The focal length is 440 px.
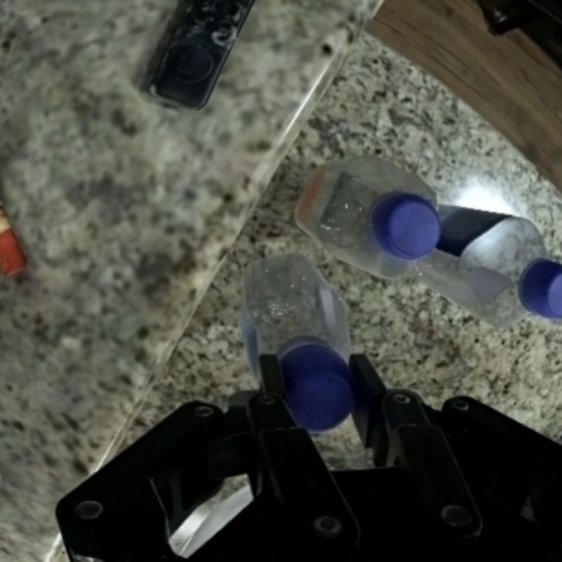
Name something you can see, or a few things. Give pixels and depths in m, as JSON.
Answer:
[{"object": "plastic bottle", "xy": [340, 210], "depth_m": 0.227}, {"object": "black remote control", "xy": [230, 4], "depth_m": 0.206}]

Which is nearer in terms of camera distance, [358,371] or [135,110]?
[358,371]

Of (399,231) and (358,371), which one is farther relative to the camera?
(399,231)

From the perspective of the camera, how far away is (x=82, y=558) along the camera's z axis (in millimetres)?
69

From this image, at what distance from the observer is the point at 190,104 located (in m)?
0.217

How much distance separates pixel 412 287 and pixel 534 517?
1.023 feet

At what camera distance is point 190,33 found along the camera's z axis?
0.684ft

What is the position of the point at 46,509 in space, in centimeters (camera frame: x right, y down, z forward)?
(-18.8, 18.3, 28.2)

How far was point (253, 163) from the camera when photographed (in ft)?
0.787

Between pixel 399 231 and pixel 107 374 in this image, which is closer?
pixel 399 231

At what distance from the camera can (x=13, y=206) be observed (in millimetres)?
232

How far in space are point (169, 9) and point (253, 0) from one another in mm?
49

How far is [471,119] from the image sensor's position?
356 mm

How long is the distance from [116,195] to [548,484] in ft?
0.792

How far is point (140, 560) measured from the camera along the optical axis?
7.1cm

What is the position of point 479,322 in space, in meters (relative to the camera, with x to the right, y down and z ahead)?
(0.196, 0.037, 0.400)

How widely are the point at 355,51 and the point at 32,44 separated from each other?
0.251 m

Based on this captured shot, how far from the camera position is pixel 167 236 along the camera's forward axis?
9.64 inches
